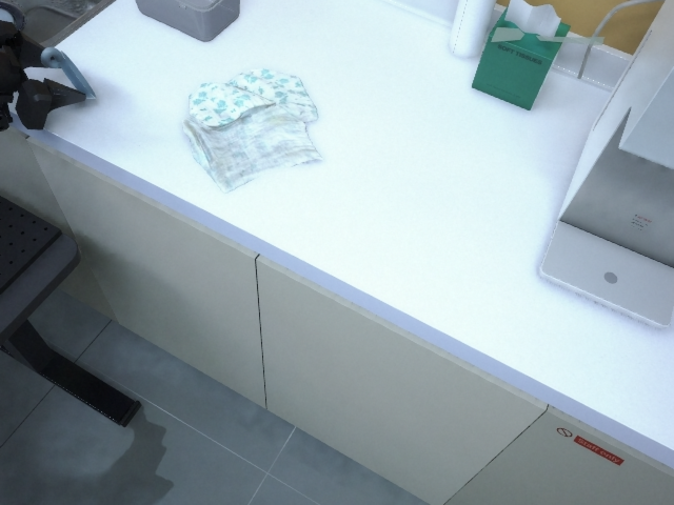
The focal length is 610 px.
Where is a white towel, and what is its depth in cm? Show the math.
Position in the image: (236, 153)
Edges: (191, 146), (313, 103)
Size in pixels = √((313 − 191)² + (146 − 103)²) = 129 px
Physical size ≈ 21.3 cm
Depth = focal length × physical size ÷ size in pixels = 610 × 21.3 ÷ 129 = 100.7 cm
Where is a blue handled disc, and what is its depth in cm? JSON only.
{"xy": [73, 76], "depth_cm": 90.6}
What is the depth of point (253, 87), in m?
0.995
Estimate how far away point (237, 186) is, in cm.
90.4
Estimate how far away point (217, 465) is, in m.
1.507
